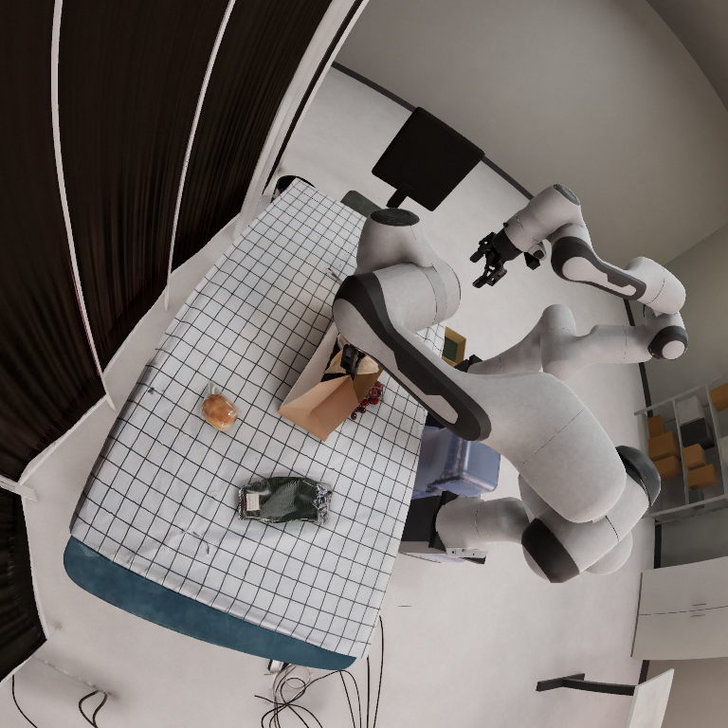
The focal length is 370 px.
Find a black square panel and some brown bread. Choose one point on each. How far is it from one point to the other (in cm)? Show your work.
Black square panel: pixel (420, 166), depth ≈ 164.7 cm
Brown bread: pixel (211, 409), depth ≈ 75.3 cm
Offset across the image ≈ 123.5 cm
Depth offset = 164.7 - 75.3 = 89.4 cm
Total distance = √(offset across the image² + depth offset²) = √(123.5² + 89.4²) = 152.5 cm
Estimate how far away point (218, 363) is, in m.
0.846
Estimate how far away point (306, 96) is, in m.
1.314
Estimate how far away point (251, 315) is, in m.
0.941
